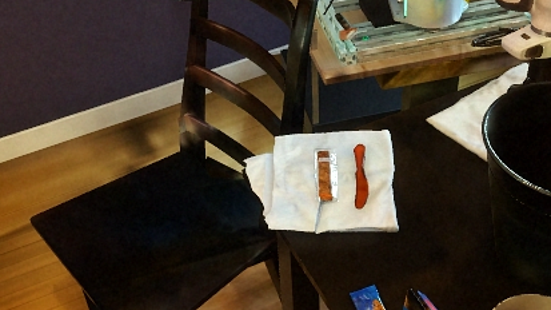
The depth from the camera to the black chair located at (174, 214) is 1.90 m.
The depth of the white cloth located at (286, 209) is 1.45 m.
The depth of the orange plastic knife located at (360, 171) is 1.50 m.
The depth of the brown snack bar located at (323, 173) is 1.49 m.
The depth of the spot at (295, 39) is 1.54 m.
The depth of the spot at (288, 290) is 1.79 m.
